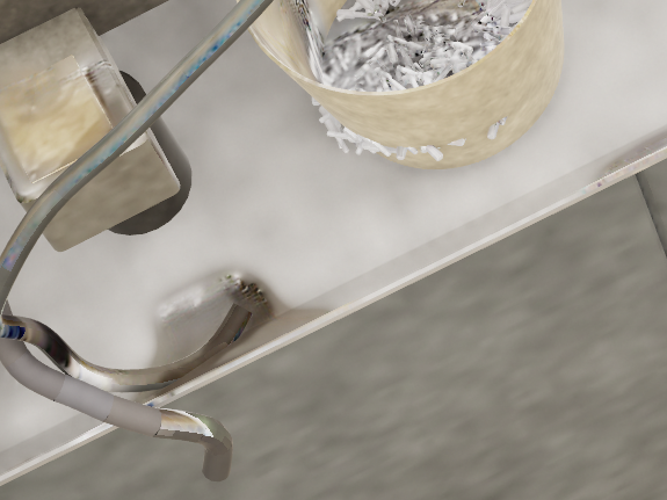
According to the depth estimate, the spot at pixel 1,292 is 2.20 meters from the camera.
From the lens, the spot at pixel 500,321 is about 2.60 meters away.
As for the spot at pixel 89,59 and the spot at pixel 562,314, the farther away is the spot at pixel 562,314.
